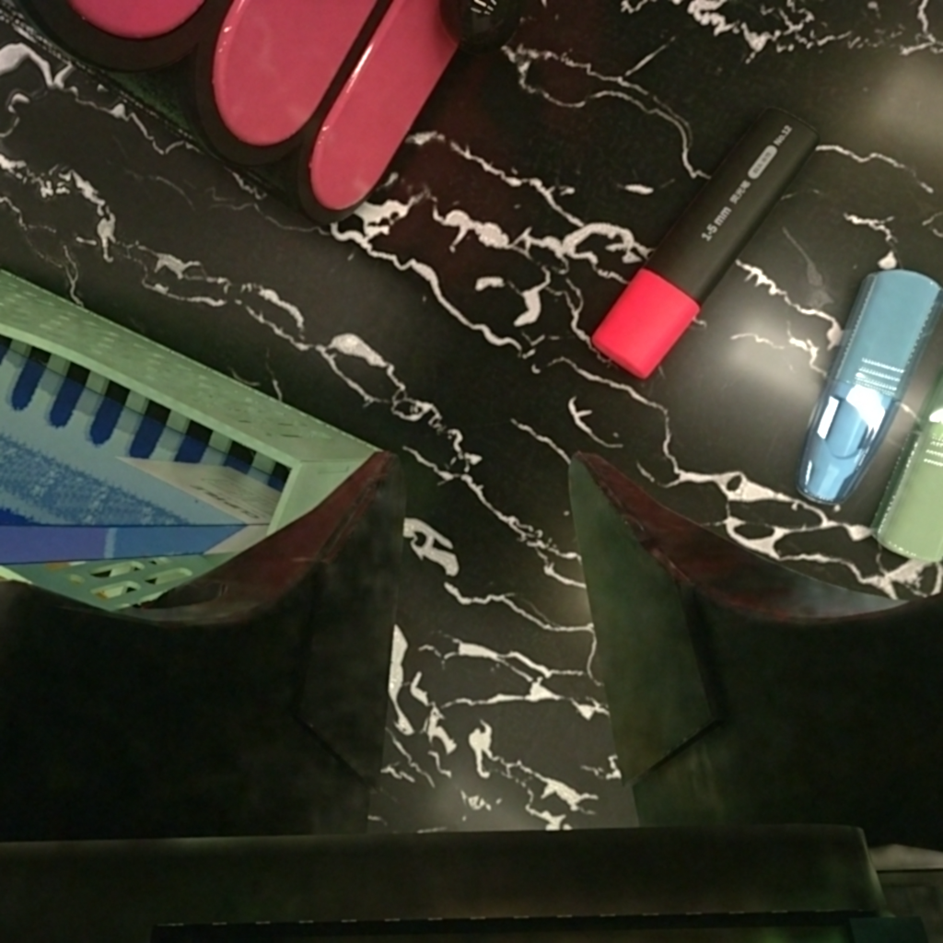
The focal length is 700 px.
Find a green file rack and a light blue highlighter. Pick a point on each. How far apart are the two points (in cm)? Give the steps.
Green file rack: at (22, 315), depth: about 26.5 cm
Light blue highlighter: at (908, 300), depth: about 24.6 cm
Offset in the image plane: about 32.2 cm
Depth offset = 26.5 - 24.6 = 1.9 cm
Straight-line distance = sqrt(offset in the image plane^2 + depth offset^2) = sqrt(32.2^2 + 1.9^2) = 32.3 cm
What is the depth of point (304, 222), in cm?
31.1
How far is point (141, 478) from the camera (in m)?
0.213
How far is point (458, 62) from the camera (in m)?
0.293
